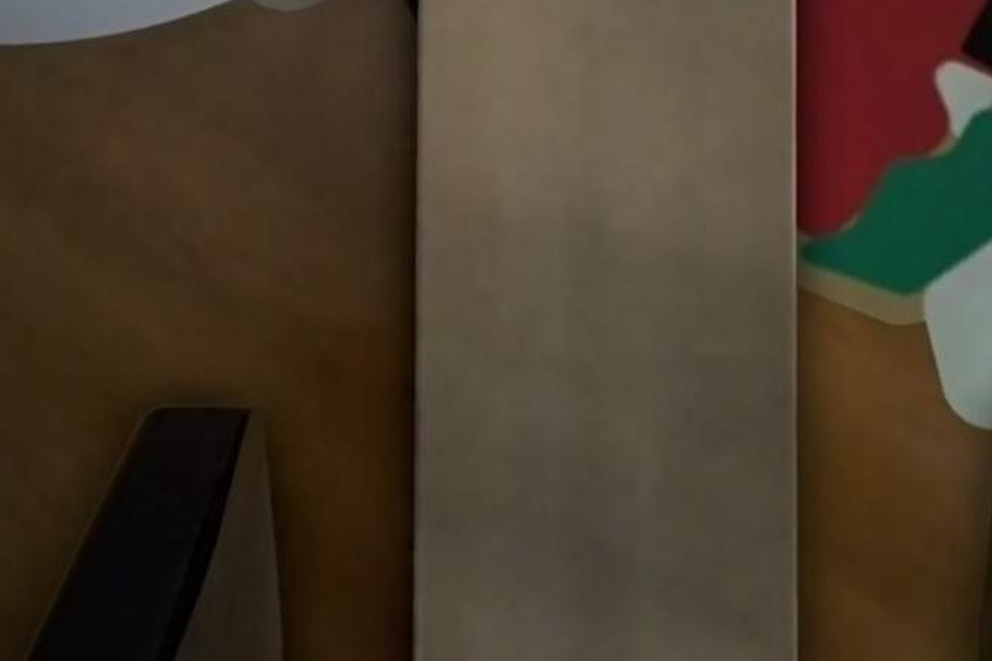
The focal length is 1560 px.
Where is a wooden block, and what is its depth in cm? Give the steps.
Position in the image: (569, 186)
Edge pixels: (416, 257), (795, 257)
Apparent span = 795 − 416 = 379 px
Actual span ≈ 2.4 cm
Depth = focal length × actual span / apparent span = 1560 × 2.4 / 379 = 9.9 cm
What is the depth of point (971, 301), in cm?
11.4
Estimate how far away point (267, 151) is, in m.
0.11
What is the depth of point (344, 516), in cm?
11.3
